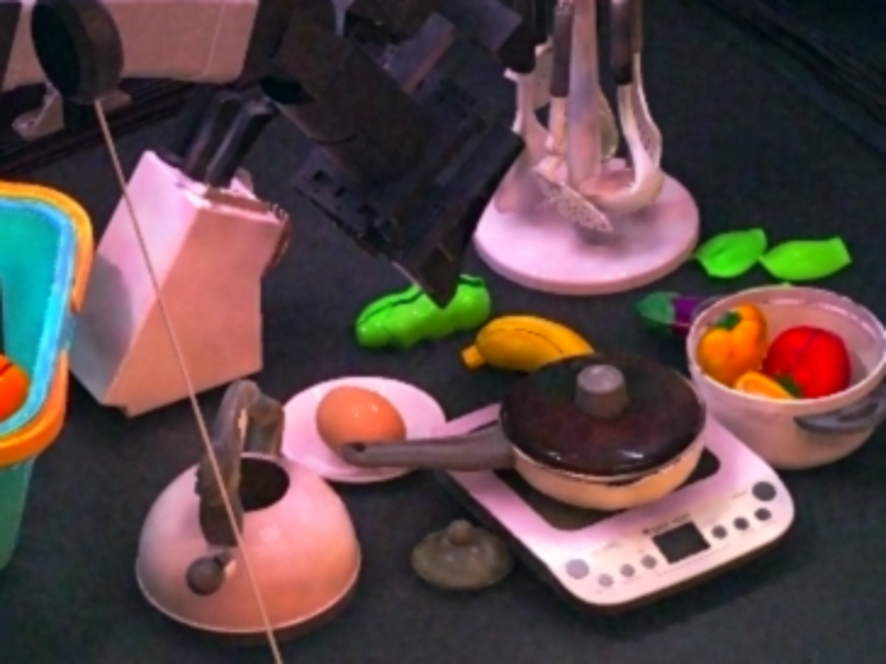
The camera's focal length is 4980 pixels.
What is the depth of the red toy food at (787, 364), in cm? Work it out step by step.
Actual size ≈ 3.7 cm
Edge pixels: (781, 386), (799, 326)
Size in pixels = √((799 − 781)² + (386 − 326)²) = 63 px
Depth = focal length × actual size / size in pixels = 4980 × 3.7 / 63 = 292.5 cm
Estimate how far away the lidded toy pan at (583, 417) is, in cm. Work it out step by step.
Actual size ≈ 11.5 cm
Edge pixels: (499, 417), (705, 417)
Size in pixels = 705 − 499 = 206 px
Depth = focal length × actual size / size in pixels = 4980 × 11.5 / 206 = 278.0 cm
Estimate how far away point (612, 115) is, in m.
3.075
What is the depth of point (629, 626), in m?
2.762
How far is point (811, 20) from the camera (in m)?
3.236
